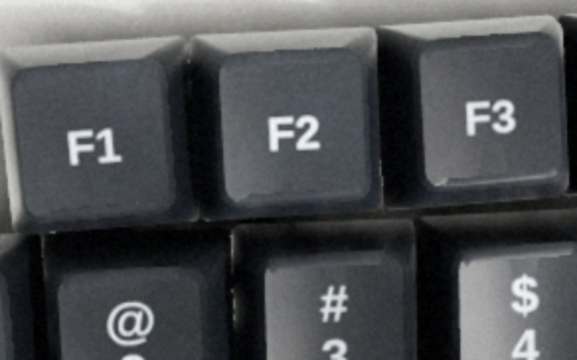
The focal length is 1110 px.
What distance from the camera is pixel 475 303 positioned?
0.103 metres

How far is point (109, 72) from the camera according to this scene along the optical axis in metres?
0.098

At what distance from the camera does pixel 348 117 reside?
100 millimetres

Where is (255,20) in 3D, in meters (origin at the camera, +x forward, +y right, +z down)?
(0.110, -0.003, -0.016)

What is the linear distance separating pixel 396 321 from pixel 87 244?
0.030m

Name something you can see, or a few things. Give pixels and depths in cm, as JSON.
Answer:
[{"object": "keycap", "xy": [493, 323], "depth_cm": 10.4}]

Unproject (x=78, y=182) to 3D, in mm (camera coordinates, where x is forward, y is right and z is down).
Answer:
(100, -19, 0)

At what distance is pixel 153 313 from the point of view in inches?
3.98

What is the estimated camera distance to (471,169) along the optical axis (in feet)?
0.334

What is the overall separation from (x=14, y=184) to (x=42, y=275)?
0.038 feet

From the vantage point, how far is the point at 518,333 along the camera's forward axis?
104mm

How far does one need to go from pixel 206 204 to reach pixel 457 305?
25 millimetres

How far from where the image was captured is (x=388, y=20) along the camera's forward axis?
0.111 metres

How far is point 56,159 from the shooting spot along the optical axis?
9.9cm
